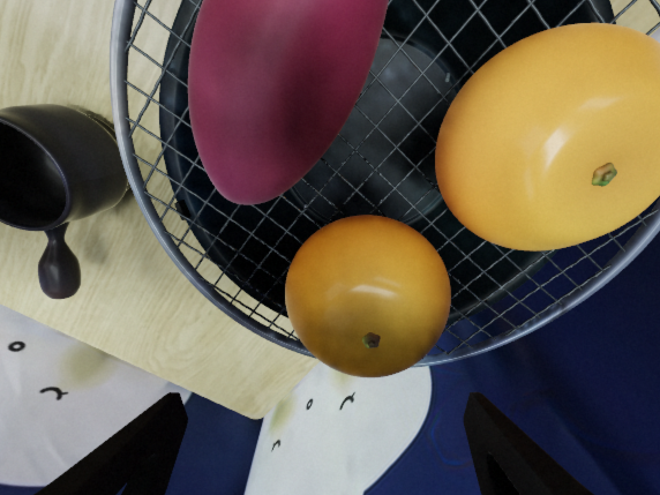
From where the picture was taken, the orange mandarin at <396, 294> is about 107 millimeters away.
Of pixel <36, 316> and the dark teapot at <23, 163>, the lower depth value goes to the dark teapot at <23, 163>.
The photo places the round wire grill at <122, 42> at a depth of 120 millimeters.
